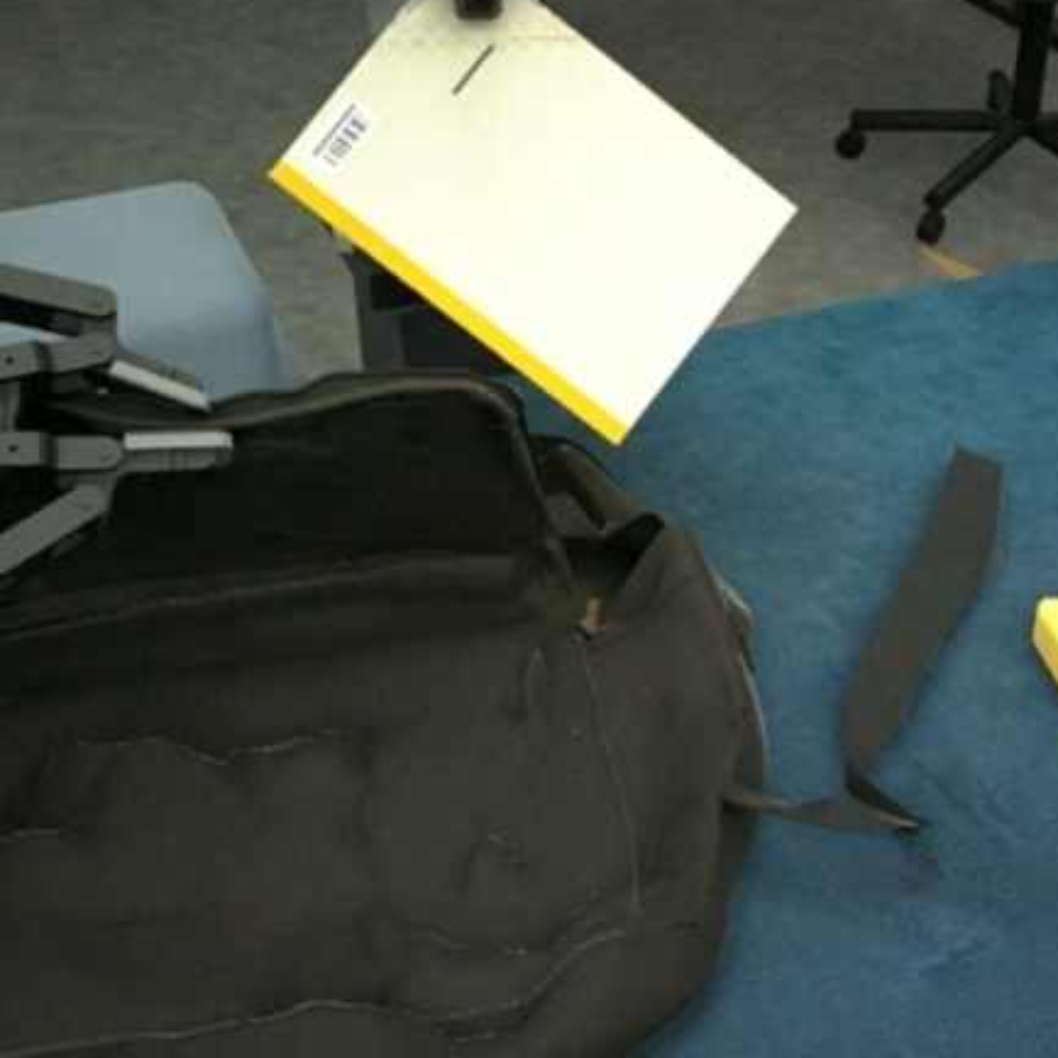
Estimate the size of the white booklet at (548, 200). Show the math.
Physical size ~ 20.7 cm
Edges: (364, 58), (708, 325)
Size in pixels = sqrt((708 - 364)**2 + (325 - 58)**2) = 435 px
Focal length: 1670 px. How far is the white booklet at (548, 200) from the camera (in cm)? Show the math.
Distance from the camera = focal length * physical size / size in pixels = 1670 * 20.7 / 435 = 79.5 cm
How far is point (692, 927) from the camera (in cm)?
64.3
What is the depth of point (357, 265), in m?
1.124
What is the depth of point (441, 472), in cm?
69.3
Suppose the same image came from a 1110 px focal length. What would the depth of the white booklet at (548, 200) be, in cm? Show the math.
Distance from the camera = focal length * physical size / size in pixels = 1110 * 20.7 / 435 = 52.8 cm
